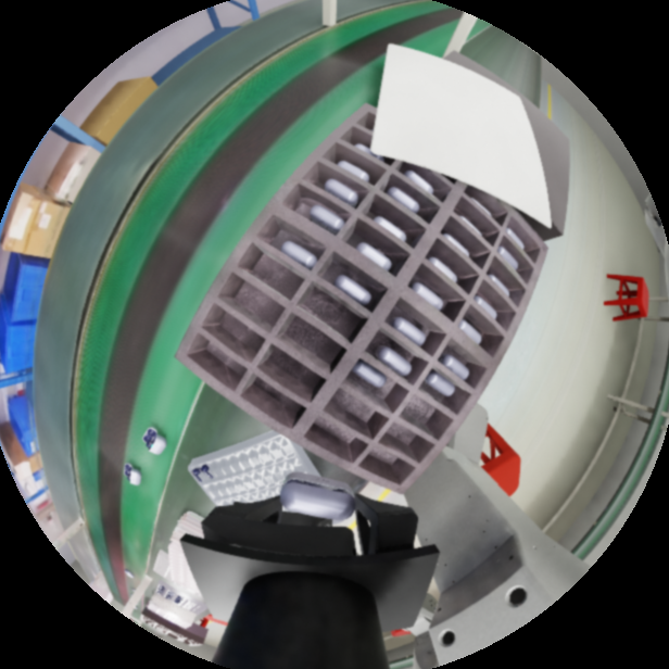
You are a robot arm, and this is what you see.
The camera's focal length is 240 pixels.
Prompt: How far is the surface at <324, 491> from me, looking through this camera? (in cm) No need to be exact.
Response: 15 centimeters

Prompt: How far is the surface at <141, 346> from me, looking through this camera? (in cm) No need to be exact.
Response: 39 centimeters

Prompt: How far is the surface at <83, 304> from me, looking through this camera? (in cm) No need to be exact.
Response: 38 centimeters

